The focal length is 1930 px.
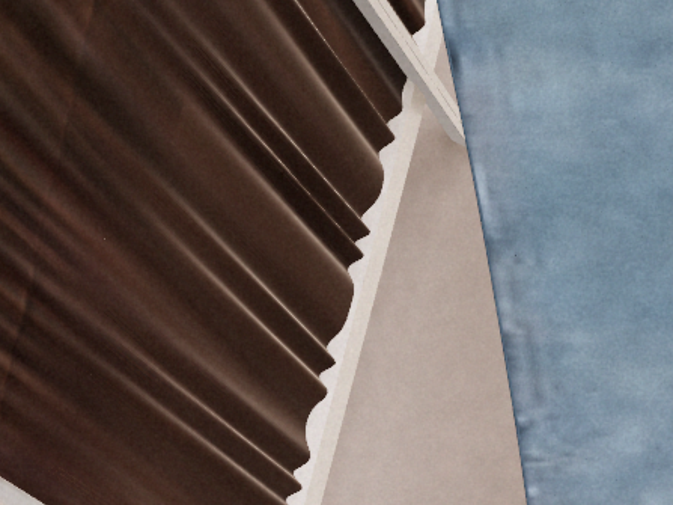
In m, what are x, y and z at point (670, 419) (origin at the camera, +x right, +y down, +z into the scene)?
(0.149, 0.075, 0.861)

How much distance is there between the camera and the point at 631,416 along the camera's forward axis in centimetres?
86.8

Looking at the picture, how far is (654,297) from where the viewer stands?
888 millimetres

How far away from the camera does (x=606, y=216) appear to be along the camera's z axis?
0.91 m

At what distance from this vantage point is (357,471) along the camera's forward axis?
67.23 inches

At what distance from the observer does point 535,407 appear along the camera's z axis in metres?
0.89

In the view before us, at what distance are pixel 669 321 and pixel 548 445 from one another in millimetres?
79

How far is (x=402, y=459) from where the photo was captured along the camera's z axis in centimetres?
169.7

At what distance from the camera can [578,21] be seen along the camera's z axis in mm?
964

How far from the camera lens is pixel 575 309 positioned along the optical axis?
2.950ft

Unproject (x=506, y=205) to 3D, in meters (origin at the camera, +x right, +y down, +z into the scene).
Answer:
(0.082, -0.022, 0.935)

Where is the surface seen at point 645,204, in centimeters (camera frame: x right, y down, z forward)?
(14.5, -2.2, 90.9)

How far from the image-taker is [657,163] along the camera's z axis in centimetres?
91.6
